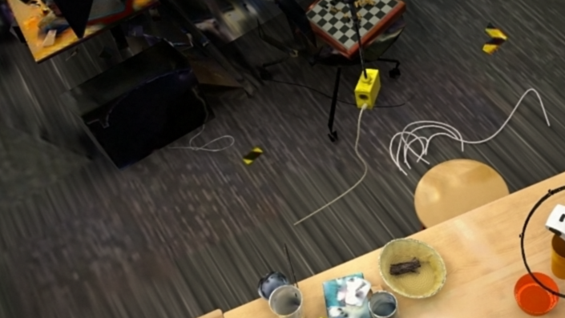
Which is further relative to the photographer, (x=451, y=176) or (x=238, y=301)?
(x=238, y=301)

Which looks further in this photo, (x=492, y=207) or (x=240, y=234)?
(x=240, y=234)

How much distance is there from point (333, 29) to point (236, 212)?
38.08 inches

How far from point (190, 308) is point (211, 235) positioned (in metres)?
0.36

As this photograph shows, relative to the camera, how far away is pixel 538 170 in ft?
10.91

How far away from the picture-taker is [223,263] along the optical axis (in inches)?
134.62

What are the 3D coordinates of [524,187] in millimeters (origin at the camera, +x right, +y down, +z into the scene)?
(1080, 126, 3297)

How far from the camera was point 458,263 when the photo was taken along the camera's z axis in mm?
2166

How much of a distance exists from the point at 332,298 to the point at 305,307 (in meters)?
0.11

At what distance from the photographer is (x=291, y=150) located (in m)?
3.68

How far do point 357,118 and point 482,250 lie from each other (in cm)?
160.7

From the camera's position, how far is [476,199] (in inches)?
102.94

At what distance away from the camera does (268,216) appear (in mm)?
3502

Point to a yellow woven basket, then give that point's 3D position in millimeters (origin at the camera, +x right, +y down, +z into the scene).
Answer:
(433, 275), at (435, 338, 2153)

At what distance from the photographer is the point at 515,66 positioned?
3.66 m

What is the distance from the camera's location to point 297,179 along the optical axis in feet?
11.73

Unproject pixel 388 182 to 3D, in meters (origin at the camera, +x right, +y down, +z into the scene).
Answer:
(0.491, 0.108, 3.462)

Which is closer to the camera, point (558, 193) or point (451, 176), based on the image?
point (558, 193)
